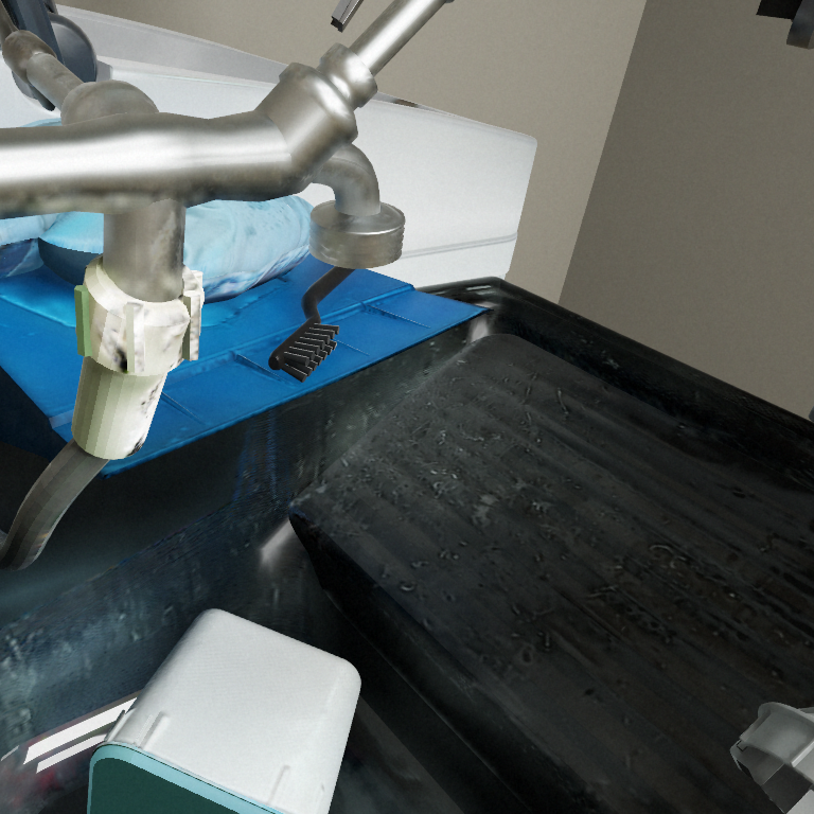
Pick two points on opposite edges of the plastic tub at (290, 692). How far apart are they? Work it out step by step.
Physical size ≈ 11.4 cm
Edges: (149, 680), (346, 743)
Size in the image = √((346 - 149)² + (743 - 680)²) = 207 px
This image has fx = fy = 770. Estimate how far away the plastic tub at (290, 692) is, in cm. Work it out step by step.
Distance = focal length · physical size / size in the image = 770 · 11.4 / 207 = 42.4 cm
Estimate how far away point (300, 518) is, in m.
0.569
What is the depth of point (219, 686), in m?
0.428
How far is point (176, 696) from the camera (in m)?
0.416
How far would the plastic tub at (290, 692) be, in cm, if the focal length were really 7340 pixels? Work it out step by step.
Distance = focal length · physical size / size in the image = 7340 · 11.4 / 207 = 404.2 cm
